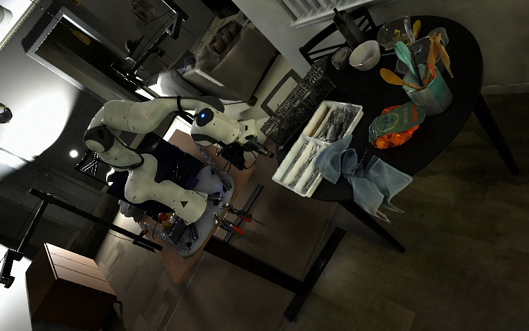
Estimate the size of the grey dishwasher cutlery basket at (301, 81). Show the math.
True span ≈ 46.4 cm
Edges: (264, 134), (320, 69)
Span in the image = sqrt((320 - 264)^2 + (134 - 69)^2) = 86 px
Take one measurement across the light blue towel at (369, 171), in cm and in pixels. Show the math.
True span ≈ 19.0 cm
Edges: (353, 194), (379, 158)
Span in the image = sqrt((379 - 353)^2 + (194 - 158)^2) = 44 px
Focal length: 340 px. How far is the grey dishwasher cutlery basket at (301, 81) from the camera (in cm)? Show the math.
Distance from the camera = focal length * true span / span in the image = 340 * 46.4 / 86 = 183.4 cm
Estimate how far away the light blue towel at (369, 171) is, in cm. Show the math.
Distance from the camera = focal length * true span / span in the image = 340 * 19.0 / 44 = 146.8 cm
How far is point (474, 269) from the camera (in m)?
1.645
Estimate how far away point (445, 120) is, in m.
1.309
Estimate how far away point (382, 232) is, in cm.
177.0
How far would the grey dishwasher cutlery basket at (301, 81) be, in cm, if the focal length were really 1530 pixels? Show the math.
Distance from the camera = focal length * true span / span in the image = 1530 * 46.4 / 86 = 825.5 cm
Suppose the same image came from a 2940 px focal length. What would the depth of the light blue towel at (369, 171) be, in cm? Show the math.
Distance from the camera = focal length * true span / span in the image = 2940 * 19.0 / 44 = 1269.5 cm
